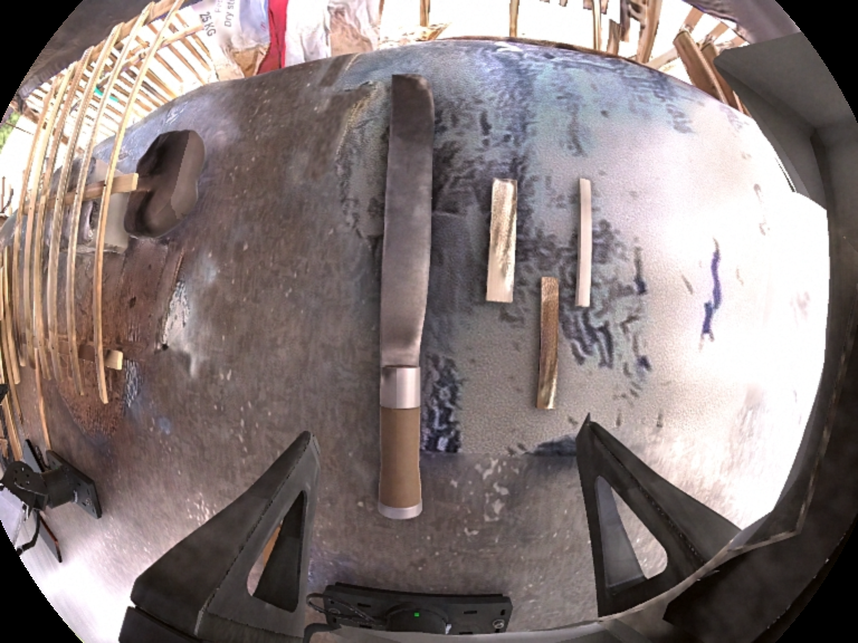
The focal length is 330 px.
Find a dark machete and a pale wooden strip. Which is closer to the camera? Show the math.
Dark machete: pixel (396, 420), depth ≈ 23.7 cm
Pale wooden strip: pixel (584, 222), depth ≈ 26.7 cm
Compare the depths: 23.7 < 26.7
Closer: dark machete
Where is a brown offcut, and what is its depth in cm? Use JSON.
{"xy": [551, 334], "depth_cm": 26.4}
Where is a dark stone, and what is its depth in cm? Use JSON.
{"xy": [174, 161], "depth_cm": 24.1}
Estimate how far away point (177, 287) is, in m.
0.285
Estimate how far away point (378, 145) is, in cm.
28.2
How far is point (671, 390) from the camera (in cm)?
26.3
